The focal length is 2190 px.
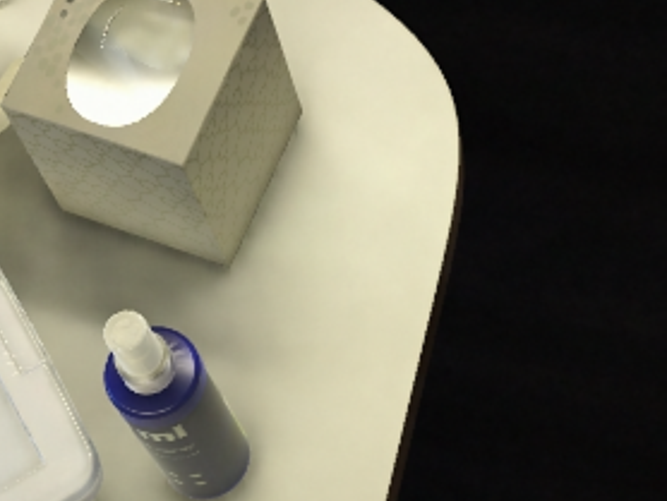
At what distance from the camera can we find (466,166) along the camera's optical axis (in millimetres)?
2112

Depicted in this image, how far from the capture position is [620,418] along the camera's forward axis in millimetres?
1986

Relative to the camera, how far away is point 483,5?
2.181m

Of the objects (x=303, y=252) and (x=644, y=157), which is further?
(x=644, y=157)

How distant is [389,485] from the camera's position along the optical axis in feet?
3.950

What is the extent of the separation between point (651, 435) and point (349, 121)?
76.9cm

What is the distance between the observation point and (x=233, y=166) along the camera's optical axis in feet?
4.021

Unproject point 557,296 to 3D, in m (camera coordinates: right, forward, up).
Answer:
(0.207, 2.043, -0.042)

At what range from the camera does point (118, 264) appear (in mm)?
1284

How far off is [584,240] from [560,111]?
0.139m

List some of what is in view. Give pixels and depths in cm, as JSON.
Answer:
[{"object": "gray tissue box", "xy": [149, 137], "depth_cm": 116.4}, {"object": "blue spray bottle", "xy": [164, 425], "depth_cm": 110.4}]

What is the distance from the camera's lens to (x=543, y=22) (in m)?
2.163

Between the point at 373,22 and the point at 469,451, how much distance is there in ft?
2.462

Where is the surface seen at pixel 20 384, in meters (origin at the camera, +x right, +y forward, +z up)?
(-0.161, 1.127, -0.069)

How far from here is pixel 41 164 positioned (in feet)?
4.080

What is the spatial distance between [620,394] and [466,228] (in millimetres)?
219
